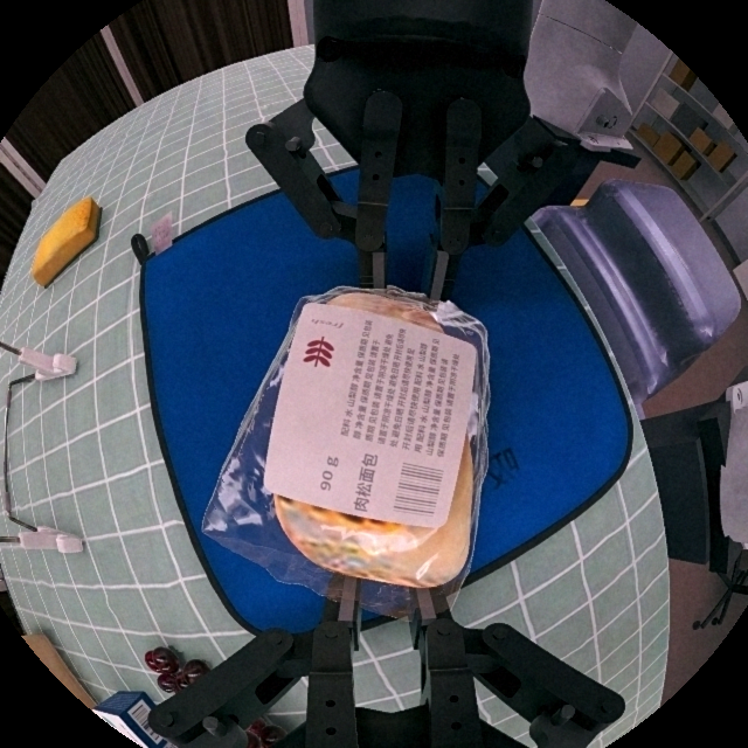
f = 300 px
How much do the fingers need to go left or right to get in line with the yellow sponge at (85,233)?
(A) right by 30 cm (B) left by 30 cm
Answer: (B)
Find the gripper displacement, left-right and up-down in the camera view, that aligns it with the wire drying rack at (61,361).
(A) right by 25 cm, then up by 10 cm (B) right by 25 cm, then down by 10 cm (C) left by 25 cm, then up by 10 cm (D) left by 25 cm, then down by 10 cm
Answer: (C)
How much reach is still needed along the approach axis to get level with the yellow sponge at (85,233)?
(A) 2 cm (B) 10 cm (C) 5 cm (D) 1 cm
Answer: (B)
